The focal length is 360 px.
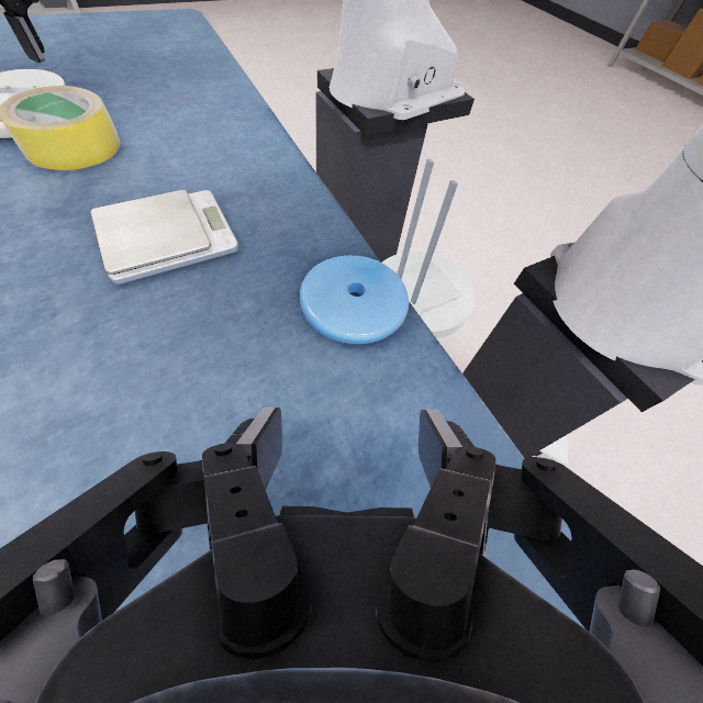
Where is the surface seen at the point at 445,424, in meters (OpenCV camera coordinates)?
(0.035, 0.027, 0.133)

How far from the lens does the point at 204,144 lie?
49.2 cm

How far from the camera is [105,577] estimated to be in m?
0.079

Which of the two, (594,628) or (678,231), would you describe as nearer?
(594,628)

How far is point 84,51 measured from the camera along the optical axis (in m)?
0.616

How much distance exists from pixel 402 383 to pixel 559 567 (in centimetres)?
22.6

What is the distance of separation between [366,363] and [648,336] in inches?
9.40

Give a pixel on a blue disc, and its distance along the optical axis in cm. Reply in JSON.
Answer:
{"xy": [357, 326], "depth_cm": 32.8}

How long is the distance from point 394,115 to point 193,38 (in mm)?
458

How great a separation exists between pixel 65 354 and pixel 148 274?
0.102m

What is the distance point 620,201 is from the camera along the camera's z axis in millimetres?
316

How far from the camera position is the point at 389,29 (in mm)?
472

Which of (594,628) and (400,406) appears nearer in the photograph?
(594,628)

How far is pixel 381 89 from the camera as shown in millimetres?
520

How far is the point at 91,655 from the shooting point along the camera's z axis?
51 mm

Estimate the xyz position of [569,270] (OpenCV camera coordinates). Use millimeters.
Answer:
(214, -79, 353)

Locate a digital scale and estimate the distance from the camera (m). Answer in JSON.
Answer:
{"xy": [140, 234], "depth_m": 0.362}

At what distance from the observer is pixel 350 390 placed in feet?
1.010

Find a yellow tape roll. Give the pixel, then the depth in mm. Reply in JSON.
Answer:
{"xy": [35, 114], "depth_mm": 444}

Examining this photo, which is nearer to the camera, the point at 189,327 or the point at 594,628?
the point at 594,628
